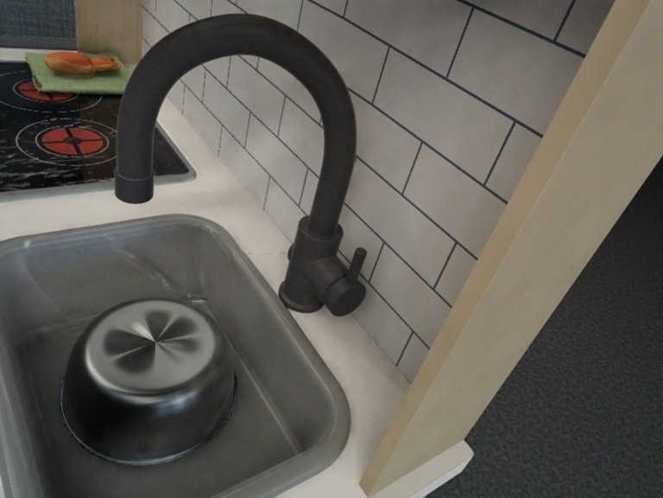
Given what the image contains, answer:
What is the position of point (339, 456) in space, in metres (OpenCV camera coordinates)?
(0.005, 0.118, 0.287)

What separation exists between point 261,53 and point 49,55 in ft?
1.343

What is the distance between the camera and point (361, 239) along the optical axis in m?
0.357

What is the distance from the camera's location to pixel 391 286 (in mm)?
340

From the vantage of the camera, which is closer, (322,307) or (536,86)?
(536,86)

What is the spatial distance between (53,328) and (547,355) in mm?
1320

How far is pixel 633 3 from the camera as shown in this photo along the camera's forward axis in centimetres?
12.8

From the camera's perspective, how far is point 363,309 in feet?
1.215

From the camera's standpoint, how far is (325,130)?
0.298 m

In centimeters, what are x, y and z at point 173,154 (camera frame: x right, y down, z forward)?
(-15.7, -9.4, 49.7)

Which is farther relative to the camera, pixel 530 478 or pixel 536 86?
pixel 530 478

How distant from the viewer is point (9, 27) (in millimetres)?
663

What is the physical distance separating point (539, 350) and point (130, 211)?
4.190 ft

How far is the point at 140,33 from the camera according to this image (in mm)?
640

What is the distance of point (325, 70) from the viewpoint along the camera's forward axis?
0.272m

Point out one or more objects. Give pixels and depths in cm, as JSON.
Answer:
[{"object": "silver metal bowl", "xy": [142, 388], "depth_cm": 30.5}, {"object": "tap lever", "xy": [344, 298], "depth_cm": 33.0}, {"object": "orange toy", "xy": [53, 60], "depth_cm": 54.5}]

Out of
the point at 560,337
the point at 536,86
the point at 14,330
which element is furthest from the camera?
the point at 560,337

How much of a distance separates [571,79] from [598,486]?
115.7cm
